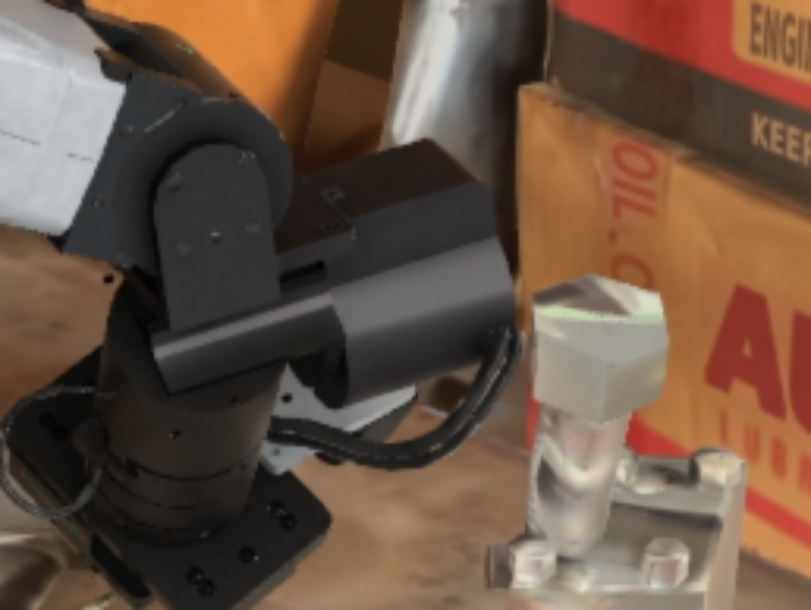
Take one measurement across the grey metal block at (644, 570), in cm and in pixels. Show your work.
Actual size: about 10.0 cm
Edges: (487, 553), (734, 581)
Size in the image = sqrt((734 - 487)^2 + (581 - 553)^2) = 249 px
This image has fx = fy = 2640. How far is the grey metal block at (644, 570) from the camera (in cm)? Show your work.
Depth = focal length * actual size / size in the image = 2640 * 10.0 / 249 = 106.0 cm
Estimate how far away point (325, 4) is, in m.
1.97
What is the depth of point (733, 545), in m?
1.06
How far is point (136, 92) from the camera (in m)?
0.74
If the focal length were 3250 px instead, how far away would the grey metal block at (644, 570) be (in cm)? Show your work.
Depth = focal length * actual size / size in the image = 3250 * 10.0 / 249 = 130.5 cm
